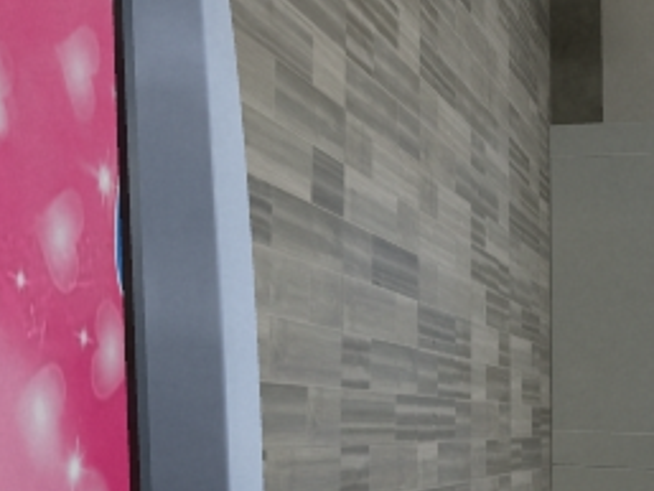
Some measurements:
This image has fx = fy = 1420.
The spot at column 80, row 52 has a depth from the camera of 0.372 m.
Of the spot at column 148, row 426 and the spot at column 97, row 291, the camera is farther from the spot at column 97, row 291.
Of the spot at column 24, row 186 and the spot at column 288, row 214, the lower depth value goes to the spot at column 24, row 186.
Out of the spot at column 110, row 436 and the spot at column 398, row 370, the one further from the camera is the spot at column 398, row 370.
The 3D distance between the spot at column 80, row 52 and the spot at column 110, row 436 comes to 0.105 m.
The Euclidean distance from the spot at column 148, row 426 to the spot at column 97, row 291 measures 0.295 m.
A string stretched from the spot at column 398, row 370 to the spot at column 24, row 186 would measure 1.627 m.
